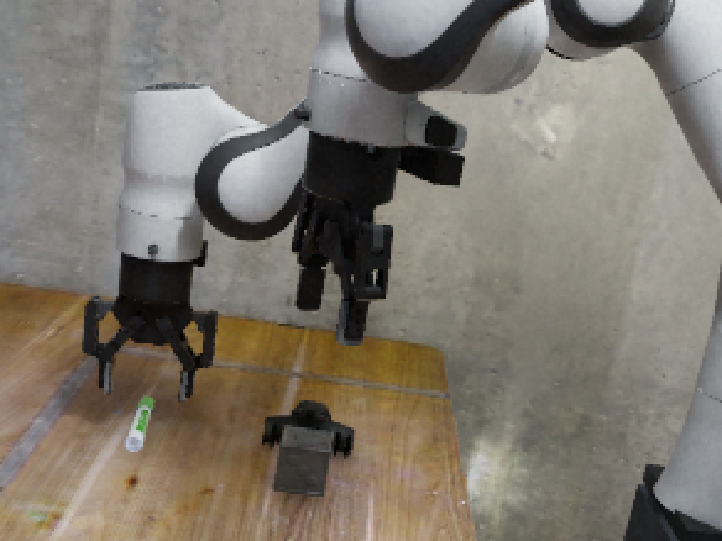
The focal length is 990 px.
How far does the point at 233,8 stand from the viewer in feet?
4.960

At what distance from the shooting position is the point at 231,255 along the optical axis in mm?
1589

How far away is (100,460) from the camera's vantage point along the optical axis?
104.8 centimetres

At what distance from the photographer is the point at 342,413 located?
1270 mm

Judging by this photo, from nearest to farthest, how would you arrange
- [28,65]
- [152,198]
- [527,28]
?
[527,28], [152,198], [28,65]

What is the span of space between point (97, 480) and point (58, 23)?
0.792 metres

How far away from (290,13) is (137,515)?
2.759 ft

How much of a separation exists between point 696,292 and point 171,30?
3.018 ft

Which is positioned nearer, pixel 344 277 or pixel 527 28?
pixel 527 28

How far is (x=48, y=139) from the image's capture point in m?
1.557

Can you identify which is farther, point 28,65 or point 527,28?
point 28,65

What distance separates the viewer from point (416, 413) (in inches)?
51.50

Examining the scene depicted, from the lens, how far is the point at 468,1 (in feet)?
2.038

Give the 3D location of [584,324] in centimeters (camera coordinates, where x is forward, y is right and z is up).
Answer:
(160.4, 36.9, -9.0)

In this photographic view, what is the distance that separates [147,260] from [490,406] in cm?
77.8

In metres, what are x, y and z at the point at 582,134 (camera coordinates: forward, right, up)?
(1.540, 0.347, 0.212)

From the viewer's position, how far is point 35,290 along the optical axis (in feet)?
5.184
